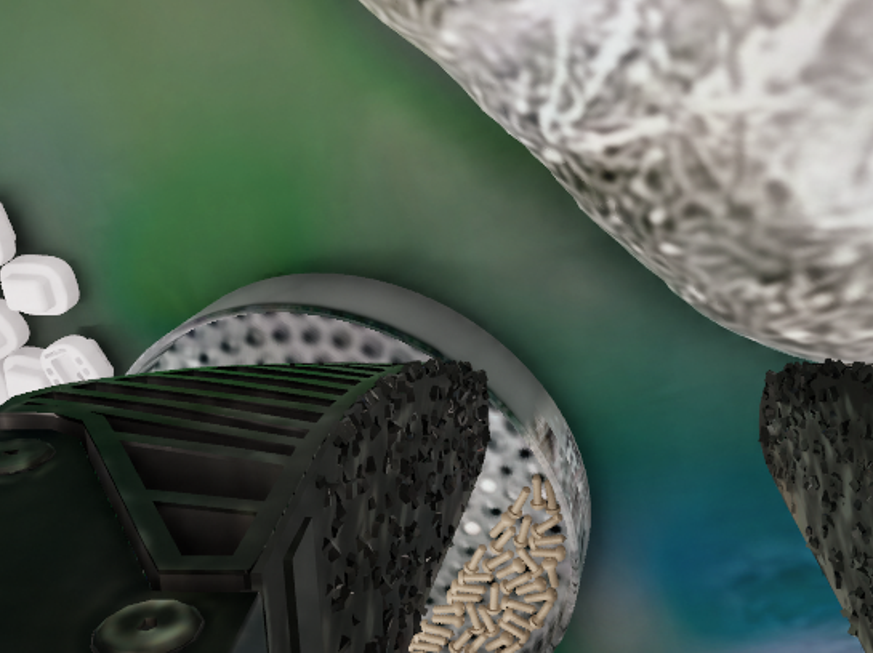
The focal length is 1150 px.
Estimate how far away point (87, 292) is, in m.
0.267
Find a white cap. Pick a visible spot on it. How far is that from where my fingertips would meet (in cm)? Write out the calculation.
Where the fingertips would meet: pixel (623, 368), depth ~ 13.0 cm
White cap: pixel (37, 282), depth ~ 25.8 cm
Ahead = object depth - fingertip depth = 25.8 - 13.0 = 12.8 cm
Right of the fingertips ~ -12.6 cm
Down from the fingertips ~ -1.2 cm
Distance = sqrt(ahead**2 + right**2 + down**2) = sqrt(12.8**2 + (-12.6)**2 + (-1.2)**2) = 18.0 cm
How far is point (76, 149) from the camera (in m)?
0.250
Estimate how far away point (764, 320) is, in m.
0.201
